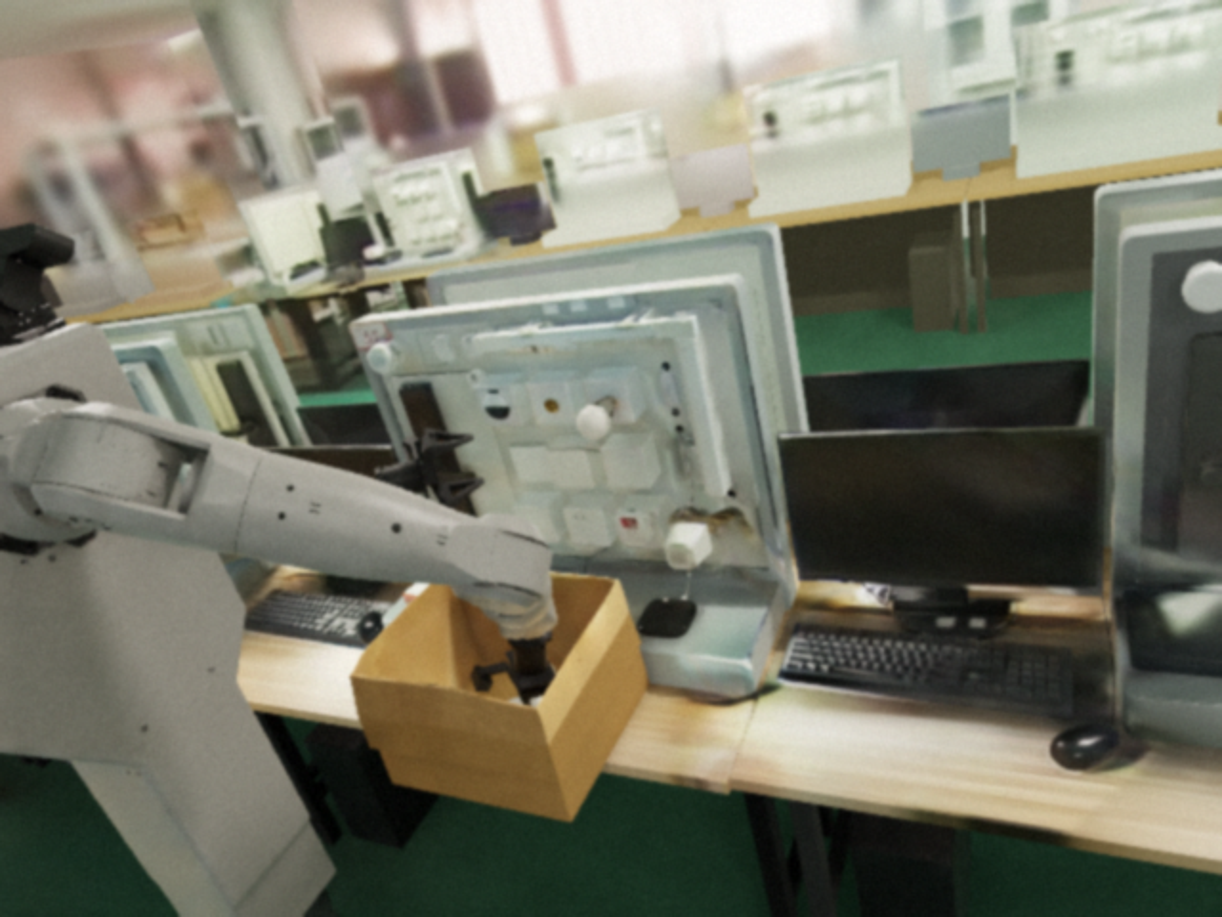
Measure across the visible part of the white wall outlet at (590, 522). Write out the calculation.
True span: about 10.2 cm
Opposite edges: (590, 495), (590, 545)
Span in pixels = 545 - 495 = 50 px
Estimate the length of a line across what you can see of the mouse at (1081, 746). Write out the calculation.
True span: about 10.4 cm
Opposite edges: (1053, 761), (1116, 729)
Span in pixels = sqrt((1116 - 1053)^2 + (761 - 729)^2) = 71 px
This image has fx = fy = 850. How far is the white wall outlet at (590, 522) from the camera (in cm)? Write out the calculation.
Depth = focal length * true span / span in pixels = 850 * 10.2 / 50 = 173.4 cm
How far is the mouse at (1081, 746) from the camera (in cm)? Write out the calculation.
Depth = focal length * true span / span in pixels = 850 * 10.4 / 71 = 124.5 cm
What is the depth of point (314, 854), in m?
1.27
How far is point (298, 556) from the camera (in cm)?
88.1
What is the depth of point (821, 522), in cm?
154.2
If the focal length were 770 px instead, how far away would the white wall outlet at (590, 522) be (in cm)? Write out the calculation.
Depth = focal length * true span / span in pixels = 770 * 10.2 / 50 = 157.1 cm
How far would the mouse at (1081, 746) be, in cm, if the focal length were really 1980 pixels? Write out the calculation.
Depth = focal length * true span / span in pixels = 1980 * 10.4 / 71 = 290.0 cm
